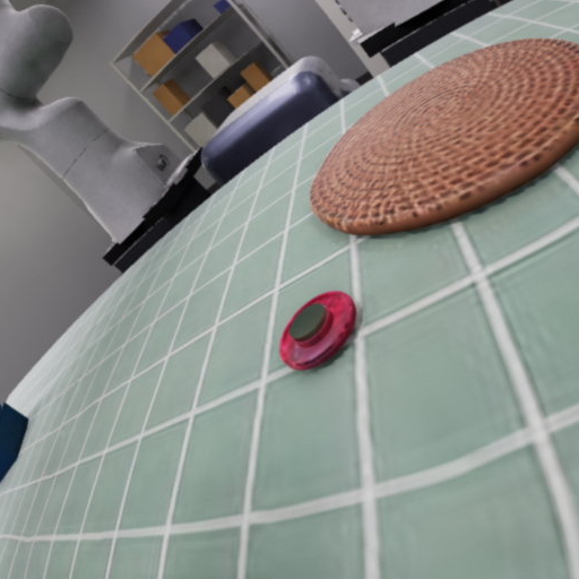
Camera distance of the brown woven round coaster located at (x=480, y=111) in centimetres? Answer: Approximately 14cm
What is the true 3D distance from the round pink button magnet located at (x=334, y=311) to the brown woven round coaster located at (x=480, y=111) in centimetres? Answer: Approximately 10cm
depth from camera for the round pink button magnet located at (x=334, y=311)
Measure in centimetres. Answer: Approximately 13cm
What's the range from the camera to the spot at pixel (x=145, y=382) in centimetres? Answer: Approximately 21cm
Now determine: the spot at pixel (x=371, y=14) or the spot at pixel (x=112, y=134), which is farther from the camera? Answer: The spot at pixel (x=112, y=134)
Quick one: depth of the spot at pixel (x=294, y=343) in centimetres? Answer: Approximately 13cm
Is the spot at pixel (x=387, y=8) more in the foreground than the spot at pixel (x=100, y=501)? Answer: No
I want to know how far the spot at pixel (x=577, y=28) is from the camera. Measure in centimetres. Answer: Approximately 15cm
